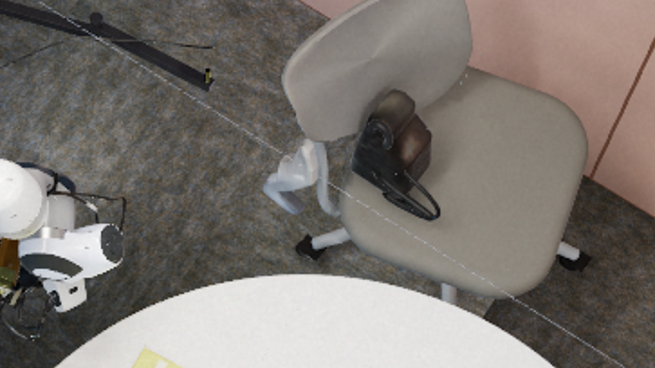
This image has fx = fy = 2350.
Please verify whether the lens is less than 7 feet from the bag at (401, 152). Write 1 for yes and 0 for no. 0
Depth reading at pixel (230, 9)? Depth: 18.4 feet.
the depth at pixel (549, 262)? Maybe 16.0 feet.
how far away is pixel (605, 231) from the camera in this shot Close to 17.9 feet.
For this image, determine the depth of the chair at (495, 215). 16.1 feet from the camera.
